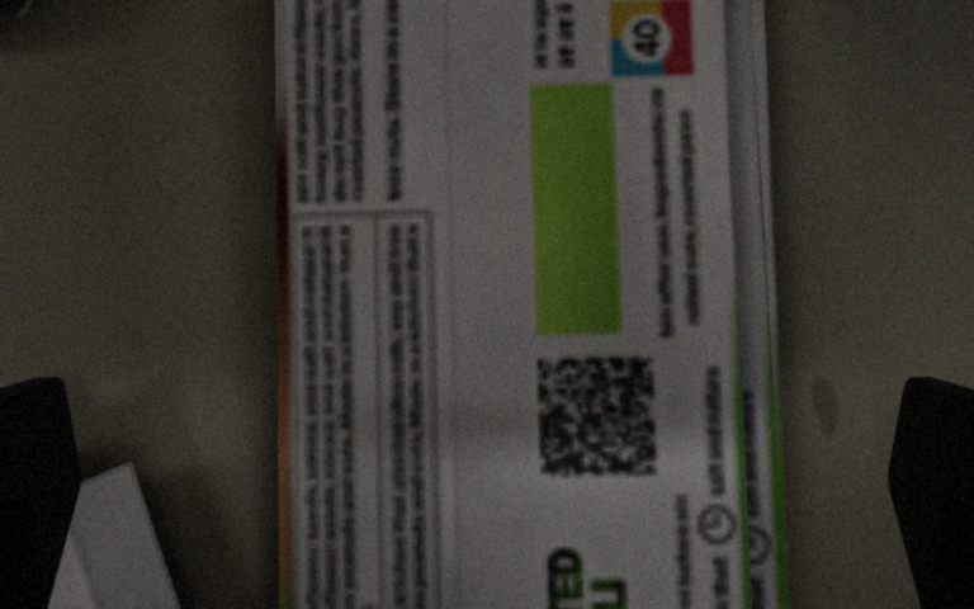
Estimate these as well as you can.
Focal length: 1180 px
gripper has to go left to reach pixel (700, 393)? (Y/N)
N
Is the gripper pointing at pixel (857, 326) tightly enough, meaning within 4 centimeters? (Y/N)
N
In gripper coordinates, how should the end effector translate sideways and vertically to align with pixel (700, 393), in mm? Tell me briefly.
Go 36 millimeters right and 30 millimeters down.
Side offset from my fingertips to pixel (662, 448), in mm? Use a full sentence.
The side offset from the fingertips to pixel (662, 448) works out to 30 millimeters right.
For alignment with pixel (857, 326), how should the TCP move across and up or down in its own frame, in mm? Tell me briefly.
It's 68 millimeters right and 28 millimeters down.
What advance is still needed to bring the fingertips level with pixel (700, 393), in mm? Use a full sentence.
Along the tool axis, pixel (700, 393) sits beyond the tool tip by 57 millimeters.
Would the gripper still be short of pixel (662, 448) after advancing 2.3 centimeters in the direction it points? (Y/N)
Y
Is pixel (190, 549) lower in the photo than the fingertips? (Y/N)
Y.
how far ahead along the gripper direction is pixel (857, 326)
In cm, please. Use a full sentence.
Along the tool axis, pixel (857, 326) sits beyond the tool tip by 7.8 centimeters.
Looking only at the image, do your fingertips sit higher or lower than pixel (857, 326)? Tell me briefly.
The fingertips are lower in the image.
